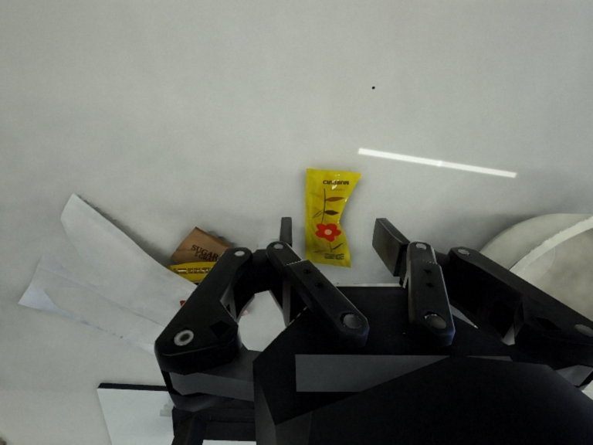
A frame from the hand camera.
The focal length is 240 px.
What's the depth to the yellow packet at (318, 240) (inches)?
About 7.4 inches from the camera.

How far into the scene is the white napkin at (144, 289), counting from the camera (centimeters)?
Close to 20.1 centimeters.

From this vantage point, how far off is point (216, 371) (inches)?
Depth: 2.8 inches.

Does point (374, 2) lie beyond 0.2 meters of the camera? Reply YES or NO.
NO.

